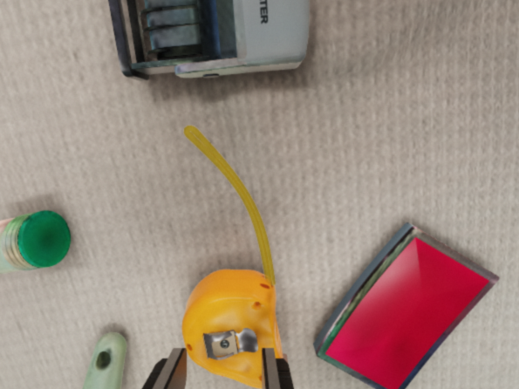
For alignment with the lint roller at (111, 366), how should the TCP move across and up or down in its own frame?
Left by 0.089 meters, down by 0.033 meters.
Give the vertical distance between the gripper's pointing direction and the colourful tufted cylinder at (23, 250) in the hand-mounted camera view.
Up by 0.062 meters.
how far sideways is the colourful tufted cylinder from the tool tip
Left by 0.121 meters.
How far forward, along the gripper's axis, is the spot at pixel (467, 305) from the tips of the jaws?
About 0.047 meters.
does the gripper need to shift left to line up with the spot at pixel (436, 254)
No.
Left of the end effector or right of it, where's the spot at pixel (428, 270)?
Right.
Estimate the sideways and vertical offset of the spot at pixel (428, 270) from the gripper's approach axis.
Right by 0.138 meters, up by 0.042 meters.
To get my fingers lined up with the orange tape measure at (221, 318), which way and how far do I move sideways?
Left by 0.003 meters.
